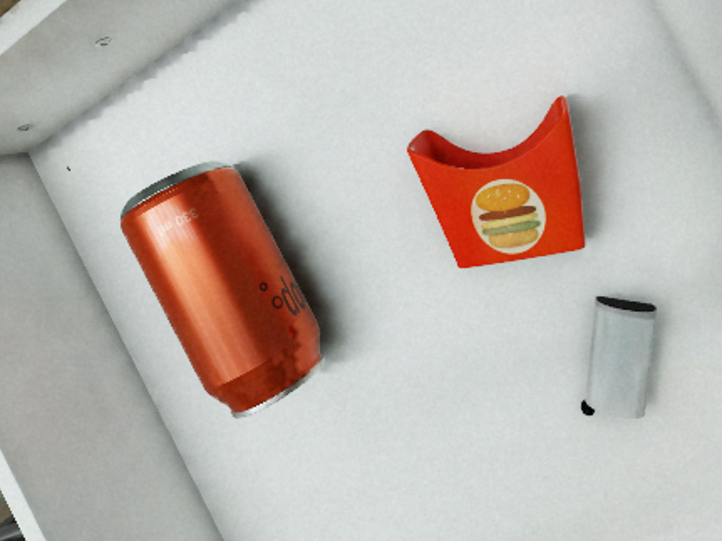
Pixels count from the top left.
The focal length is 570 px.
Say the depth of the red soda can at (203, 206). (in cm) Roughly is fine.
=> about 28 centimeters
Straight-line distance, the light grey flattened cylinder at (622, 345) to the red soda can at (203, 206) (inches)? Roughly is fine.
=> about 8 inches
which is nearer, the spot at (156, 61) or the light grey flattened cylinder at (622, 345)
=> the light grey flattened cylinder at (622, 345)
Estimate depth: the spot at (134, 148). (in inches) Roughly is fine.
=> about 14 inches
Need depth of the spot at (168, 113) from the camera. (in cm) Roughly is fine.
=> about 33 centimeters
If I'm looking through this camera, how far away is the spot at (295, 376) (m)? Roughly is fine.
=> about 0.29 meters
